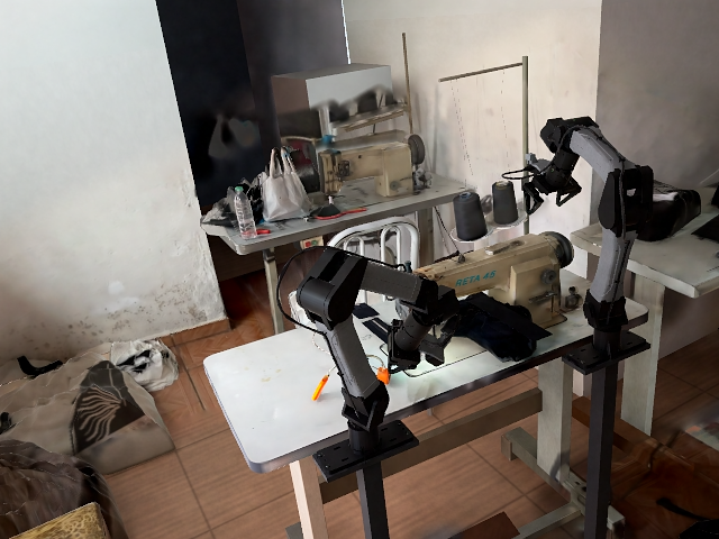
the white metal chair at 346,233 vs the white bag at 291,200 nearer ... The white metal chair.
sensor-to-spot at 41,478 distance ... 2.13 metres.
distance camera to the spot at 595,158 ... 1.37 metres.
